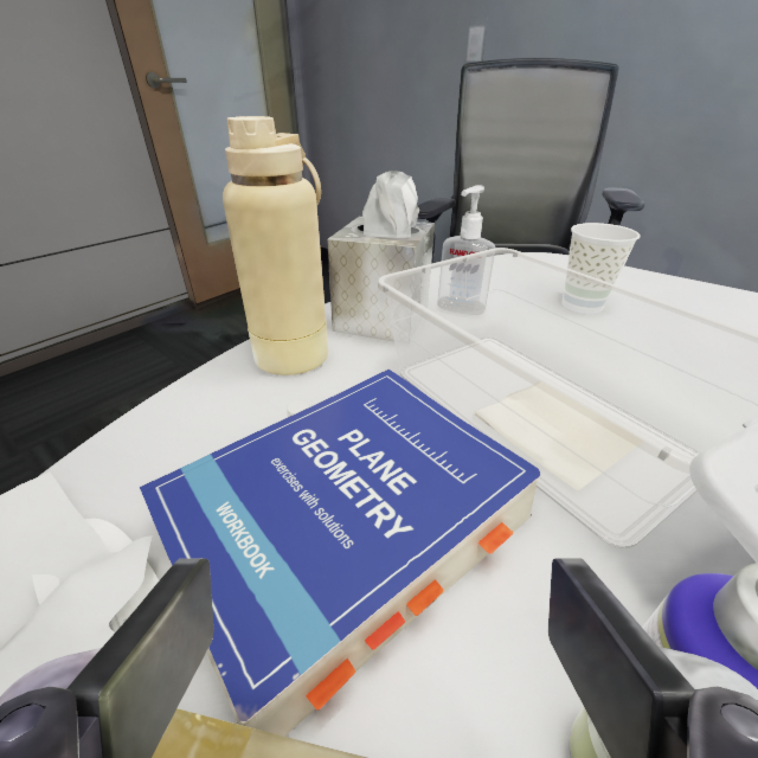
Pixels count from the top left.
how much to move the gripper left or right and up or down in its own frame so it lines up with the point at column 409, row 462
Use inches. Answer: The alignment correction needed for the point at column 409, row 462 in the gripper's own frame is 0.9 inches to the right and 1.6 inches down.
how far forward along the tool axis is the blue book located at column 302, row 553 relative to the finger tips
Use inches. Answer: The blue book located at column 302, row 553 is 5.5 inches ahead.
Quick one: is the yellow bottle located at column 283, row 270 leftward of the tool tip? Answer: yep
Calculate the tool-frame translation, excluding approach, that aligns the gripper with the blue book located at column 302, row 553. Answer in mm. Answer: Aligning the claw with the blue book located at column 302, row 553 in the end effector's frame takes 48 millimeters to the left and 76 millimeters down.
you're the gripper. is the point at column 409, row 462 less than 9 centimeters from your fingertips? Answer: nope
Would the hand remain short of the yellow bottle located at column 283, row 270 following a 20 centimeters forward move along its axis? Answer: yep
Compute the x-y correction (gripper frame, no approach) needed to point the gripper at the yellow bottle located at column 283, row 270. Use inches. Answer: Move 3.8 inches to the left and 4.7 inches up.
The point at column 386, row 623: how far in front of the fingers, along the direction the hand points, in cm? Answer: It's 11.8 centimeters.
